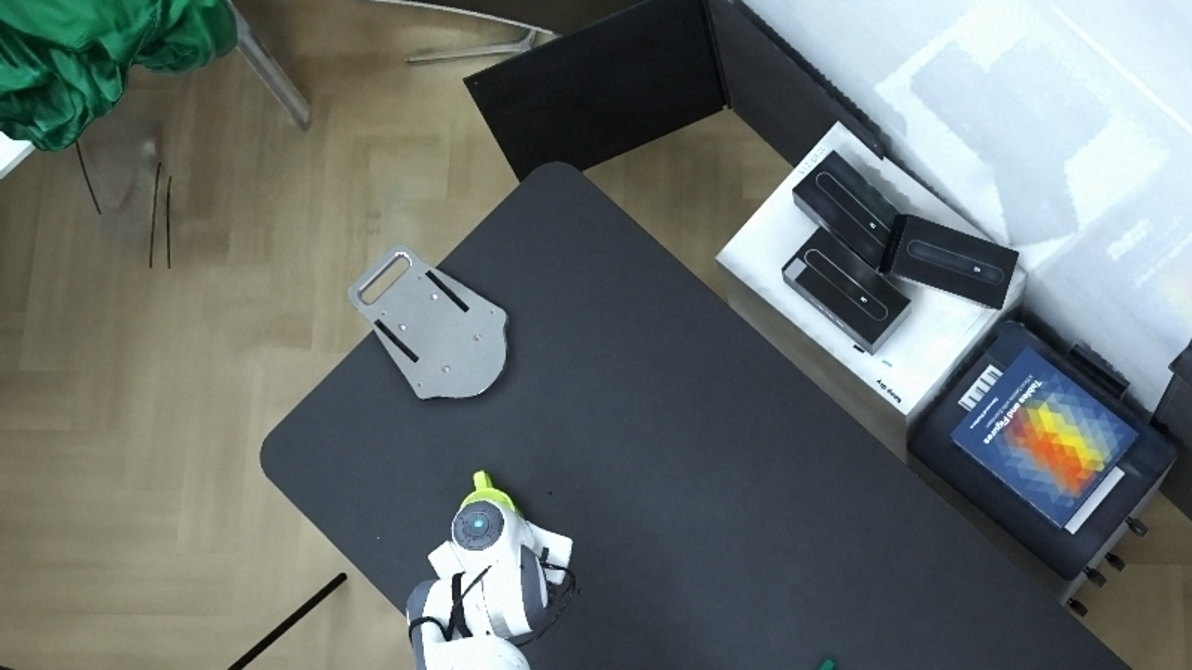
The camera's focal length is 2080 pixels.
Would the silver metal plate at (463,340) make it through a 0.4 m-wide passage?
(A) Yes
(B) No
A
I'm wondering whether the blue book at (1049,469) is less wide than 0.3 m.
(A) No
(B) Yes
B
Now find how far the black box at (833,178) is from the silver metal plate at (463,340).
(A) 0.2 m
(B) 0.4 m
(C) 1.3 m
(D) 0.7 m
D
